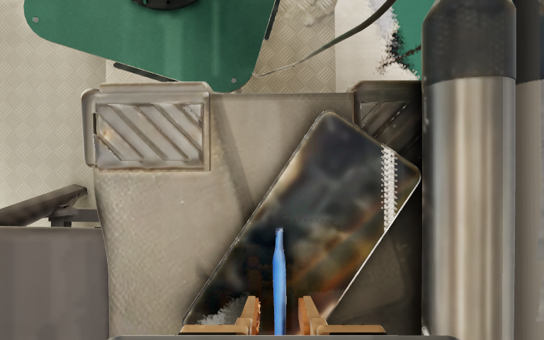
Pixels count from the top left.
[INFO] wrist-cam gripper alignment to point 293,252 (cm): right: 0.9; up: 3.1
[INFO] sideways alignment to point 300,193 (cm): right: 1.3
[INFO] point 319,159 sideways correction (cm): right: 2.4
[INFO] forward gap from fingertips along the gripper's axis to point 319,159 (cm): 0.8
[INFO] end effector to point 293,252 axial (cm): 0.7
